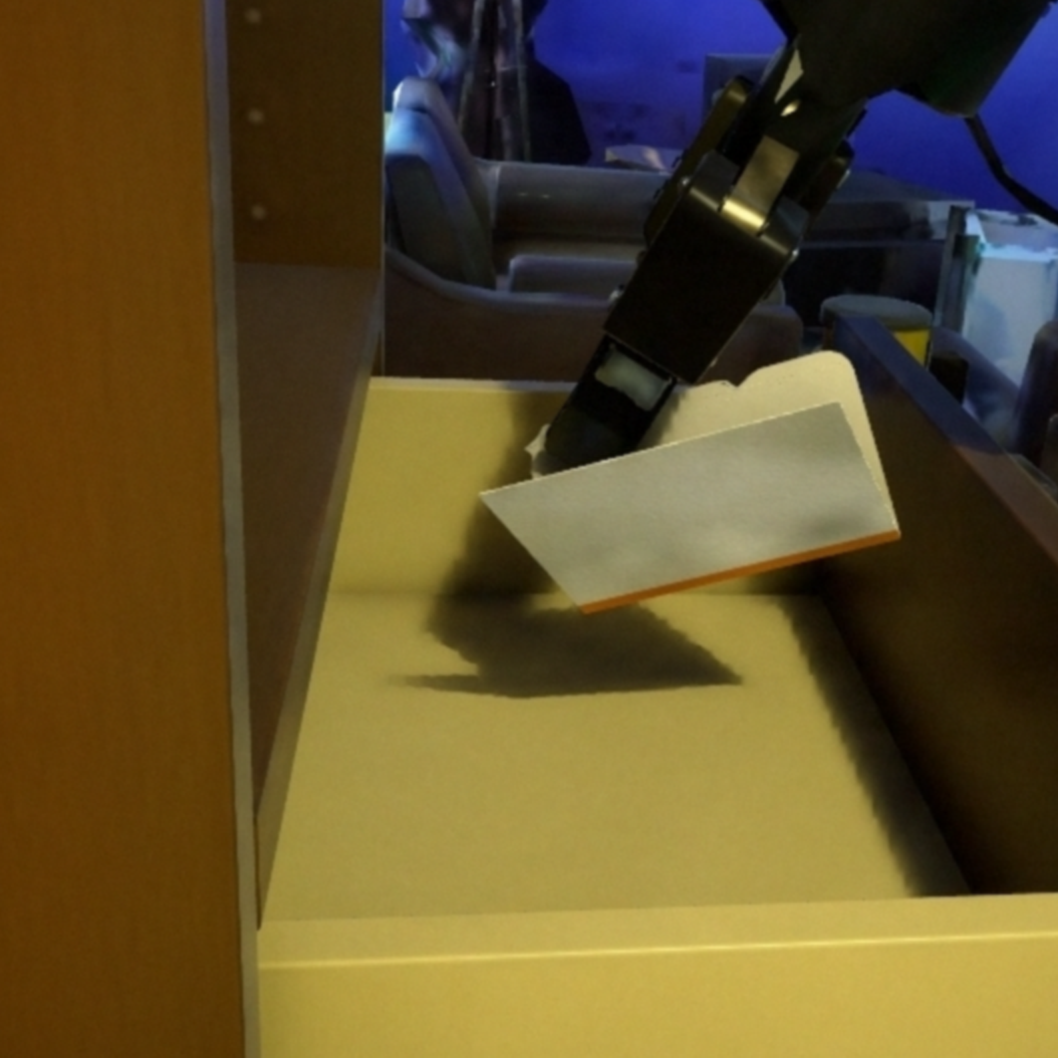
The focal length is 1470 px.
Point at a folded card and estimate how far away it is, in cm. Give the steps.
Location: (744, 501)
Edge pixels: (516, 536), (874, 441)
Size in pixels = sqrt((874 - 516)^2 + (536 - 441)^2) = 370 px
Actual size: about 9.7 cm
Distance = focal length * actual size / size in pixels = 1470 * 9.7 / 370 = 38.5 cm
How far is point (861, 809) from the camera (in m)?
0.43
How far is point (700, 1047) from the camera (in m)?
0.26
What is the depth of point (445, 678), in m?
0.49
